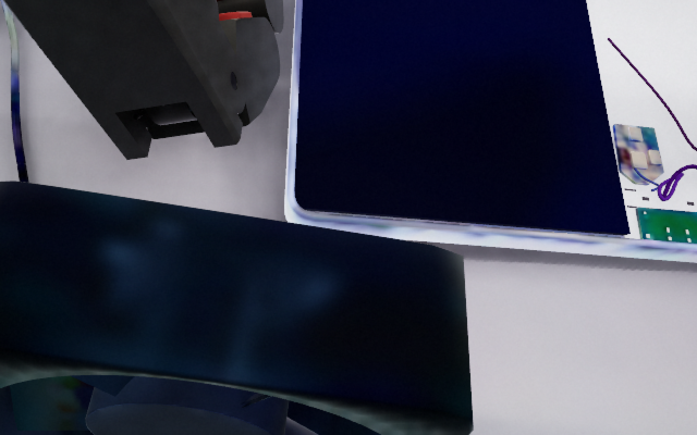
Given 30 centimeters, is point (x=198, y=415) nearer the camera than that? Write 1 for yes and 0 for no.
1
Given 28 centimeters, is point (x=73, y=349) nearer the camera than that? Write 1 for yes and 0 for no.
1
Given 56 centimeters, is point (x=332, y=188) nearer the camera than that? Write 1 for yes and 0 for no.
1
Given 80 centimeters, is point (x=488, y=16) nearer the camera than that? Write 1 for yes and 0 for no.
1
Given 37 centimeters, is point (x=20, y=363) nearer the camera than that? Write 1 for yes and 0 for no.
1
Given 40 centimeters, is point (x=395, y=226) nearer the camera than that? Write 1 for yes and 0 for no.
1
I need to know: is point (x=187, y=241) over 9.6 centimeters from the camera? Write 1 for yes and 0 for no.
1
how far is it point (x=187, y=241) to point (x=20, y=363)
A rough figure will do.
That's roughly 4 centimeters.
